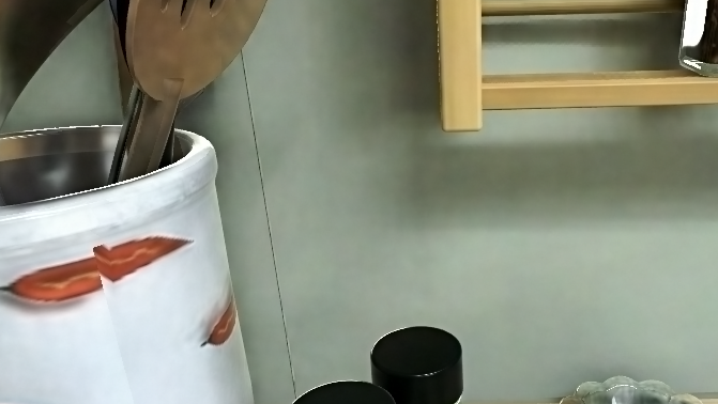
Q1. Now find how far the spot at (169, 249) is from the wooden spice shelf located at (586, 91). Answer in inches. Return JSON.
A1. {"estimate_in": 6.9}

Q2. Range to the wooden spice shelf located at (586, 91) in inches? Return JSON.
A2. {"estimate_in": 9.2}

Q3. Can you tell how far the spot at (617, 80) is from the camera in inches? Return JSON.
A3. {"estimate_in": 9.3}

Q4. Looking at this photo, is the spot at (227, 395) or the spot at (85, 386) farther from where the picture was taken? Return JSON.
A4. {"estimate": "spot at (227, 395)"}

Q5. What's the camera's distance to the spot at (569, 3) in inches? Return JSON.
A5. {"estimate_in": 10.7}

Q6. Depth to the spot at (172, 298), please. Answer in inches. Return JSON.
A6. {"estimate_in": 9.9}

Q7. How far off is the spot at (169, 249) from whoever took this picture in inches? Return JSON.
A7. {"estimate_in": 9.7}

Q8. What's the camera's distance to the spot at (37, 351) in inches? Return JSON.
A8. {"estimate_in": 8.9}

